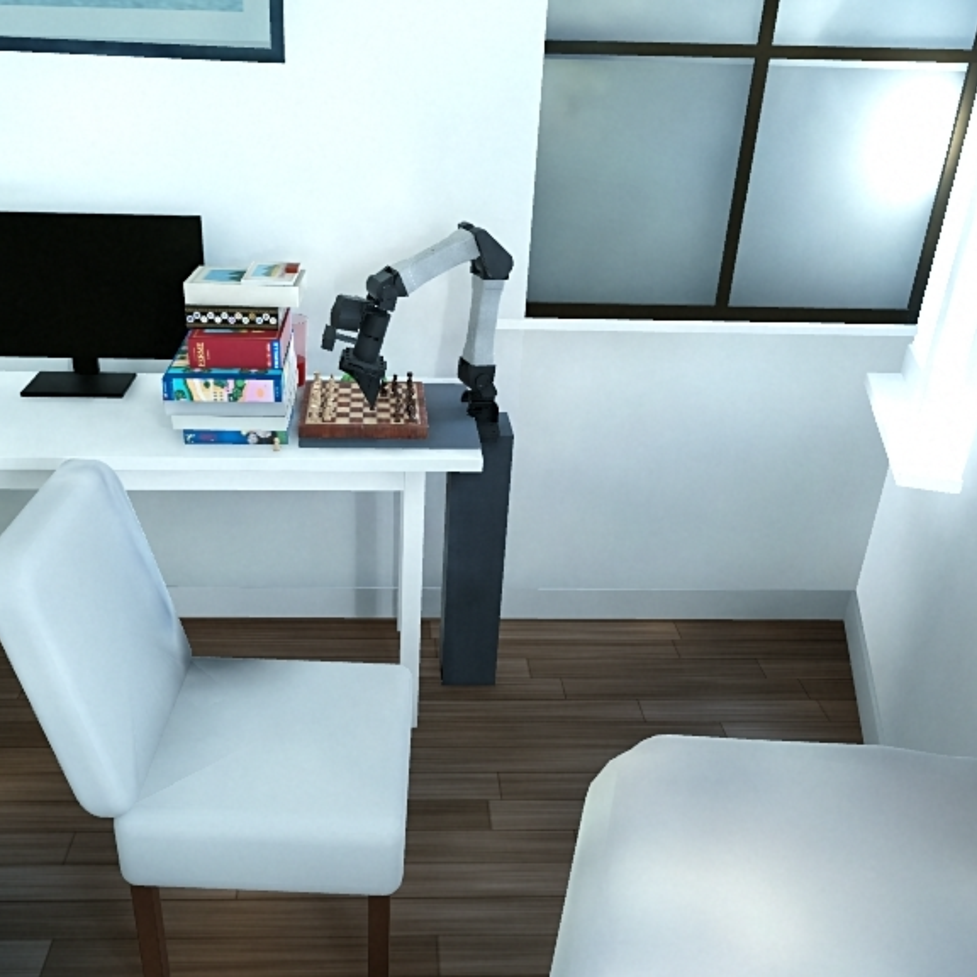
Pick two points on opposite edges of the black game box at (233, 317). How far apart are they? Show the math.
True size ≈ 20.4 cm
Edge pixels: (184, 316), (282, 319)
Size in pixels = √((282 - 184)² + (319 - 316)²) = 98 px
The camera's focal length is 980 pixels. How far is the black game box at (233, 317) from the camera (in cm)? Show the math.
Distance from the camera = focal length × true size / size in pixels = 980 × 20.4 / 98 = 204.0 cm
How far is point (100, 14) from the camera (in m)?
2.089
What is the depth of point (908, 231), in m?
2.416
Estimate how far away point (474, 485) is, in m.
2.288
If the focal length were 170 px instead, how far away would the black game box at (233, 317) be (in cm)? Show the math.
Distance from the camera = focal length × true size / size in pixels = 170 × 20.4 / 98 = 35.4 cm
